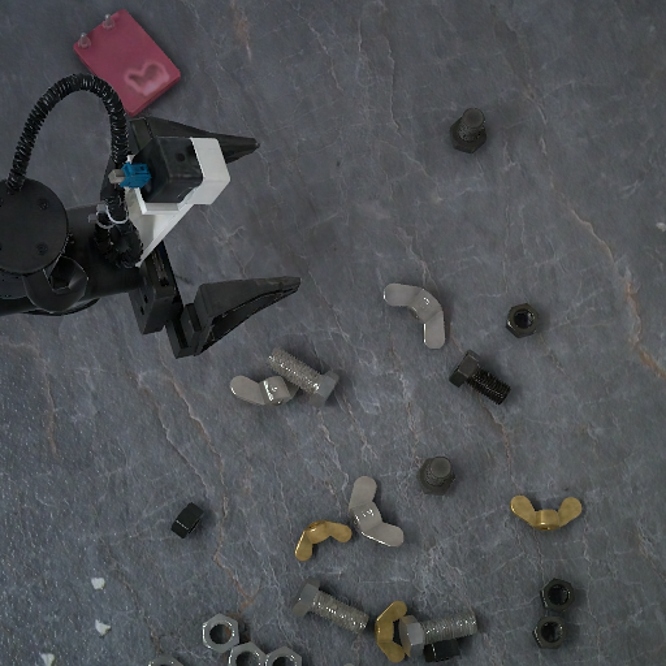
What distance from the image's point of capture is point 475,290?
1.524 metres

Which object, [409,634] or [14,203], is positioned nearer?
[14,203]

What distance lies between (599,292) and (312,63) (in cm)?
26.1

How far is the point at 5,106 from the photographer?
1.539m

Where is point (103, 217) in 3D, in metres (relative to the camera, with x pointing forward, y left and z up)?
(1.312, 0.138, 0.069)

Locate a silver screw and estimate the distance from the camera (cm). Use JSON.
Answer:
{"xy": [311, 597], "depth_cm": 144.1}

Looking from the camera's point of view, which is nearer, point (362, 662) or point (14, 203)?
point (14, 203)

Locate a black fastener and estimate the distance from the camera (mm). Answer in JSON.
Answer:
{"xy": [558, 584], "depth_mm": 1465}

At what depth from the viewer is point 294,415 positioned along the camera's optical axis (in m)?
1.495

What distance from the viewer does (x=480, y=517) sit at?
1485 mm

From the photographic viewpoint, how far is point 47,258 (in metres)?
1.258

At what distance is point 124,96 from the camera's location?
1.534 m

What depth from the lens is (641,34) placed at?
1579 millimetres

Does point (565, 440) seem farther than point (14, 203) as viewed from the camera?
Yes

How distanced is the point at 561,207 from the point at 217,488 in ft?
1.033

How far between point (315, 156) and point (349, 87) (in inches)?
2.27

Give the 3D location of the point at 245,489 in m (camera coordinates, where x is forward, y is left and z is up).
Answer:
(1.481, 0.060, -0.106)

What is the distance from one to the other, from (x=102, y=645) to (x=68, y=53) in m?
0.420

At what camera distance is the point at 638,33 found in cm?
157.9

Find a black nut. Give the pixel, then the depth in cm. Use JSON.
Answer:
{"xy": [187, 519], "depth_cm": 145.3}

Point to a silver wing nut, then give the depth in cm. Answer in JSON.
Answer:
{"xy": [393, 536], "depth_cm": 146.1}
